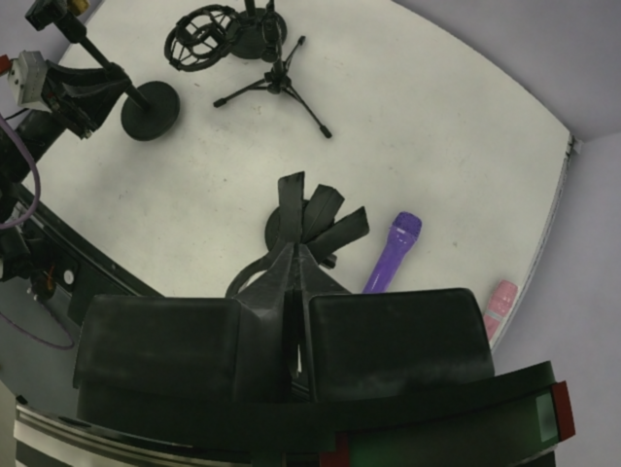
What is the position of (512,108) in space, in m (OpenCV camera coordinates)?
(0.406, -0.251, 0.479)

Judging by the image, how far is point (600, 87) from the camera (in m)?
0.330

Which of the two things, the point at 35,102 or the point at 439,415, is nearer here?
the point at 439,415

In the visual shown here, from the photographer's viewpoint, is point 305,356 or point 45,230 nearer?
point 305,356

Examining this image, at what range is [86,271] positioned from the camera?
46.2 centimetres

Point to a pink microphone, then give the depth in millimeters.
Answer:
(493,321), 448 millimeters

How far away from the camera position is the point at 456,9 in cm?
41.1

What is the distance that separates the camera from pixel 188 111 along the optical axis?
465 mm

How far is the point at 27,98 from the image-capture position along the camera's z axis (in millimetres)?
188

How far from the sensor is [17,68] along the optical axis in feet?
0.538

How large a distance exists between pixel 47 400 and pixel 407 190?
941mm

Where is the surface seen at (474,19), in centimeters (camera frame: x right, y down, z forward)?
(30.7, -39.8, 40.9)

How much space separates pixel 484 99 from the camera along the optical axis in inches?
18.80

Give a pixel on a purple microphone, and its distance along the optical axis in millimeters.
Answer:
(400, 238), 431 millimeters

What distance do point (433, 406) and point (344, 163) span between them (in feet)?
1.536

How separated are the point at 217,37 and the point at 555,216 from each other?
0.725 m

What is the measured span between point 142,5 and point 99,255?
53.8cm

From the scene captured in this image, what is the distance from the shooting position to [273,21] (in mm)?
271

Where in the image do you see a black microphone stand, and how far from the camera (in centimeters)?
(224, 48), 27.8 centimeters

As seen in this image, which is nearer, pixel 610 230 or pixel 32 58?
pixel 32 58
